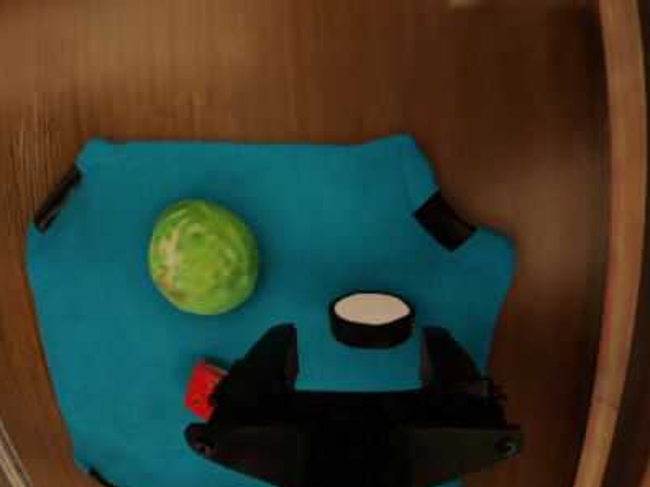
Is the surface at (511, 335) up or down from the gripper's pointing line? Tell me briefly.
It's down in the gripper's frame.
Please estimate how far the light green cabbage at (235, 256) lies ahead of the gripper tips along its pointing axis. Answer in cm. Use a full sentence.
The along-axis distance from the fingertips to the light green cabbage at (235, 256) works out to 3.3 cm.
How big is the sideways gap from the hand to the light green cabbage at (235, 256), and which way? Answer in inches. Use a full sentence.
The arm's lateral step to align the jaws with the light green cabbage at (235, 256) is 2.4 in left.
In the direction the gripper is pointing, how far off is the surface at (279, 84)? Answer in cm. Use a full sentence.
The forward offset of the surface at (279, 84) from the gripper's fingertips along the gripper's pointing direction is 5.5 cm.
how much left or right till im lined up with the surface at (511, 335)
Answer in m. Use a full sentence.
Compared with the fingertips, the surface at (511, 335) sits off to the side by 0.089 m right.
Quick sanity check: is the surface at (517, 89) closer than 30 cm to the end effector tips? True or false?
true
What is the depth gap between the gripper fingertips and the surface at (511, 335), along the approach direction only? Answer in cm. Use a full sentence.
The axial distance from the jaws to the surface at (511, 335) is 5.7 cm.
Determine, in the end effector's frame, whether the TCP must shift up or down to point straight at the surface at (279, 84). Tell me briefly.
Move up.
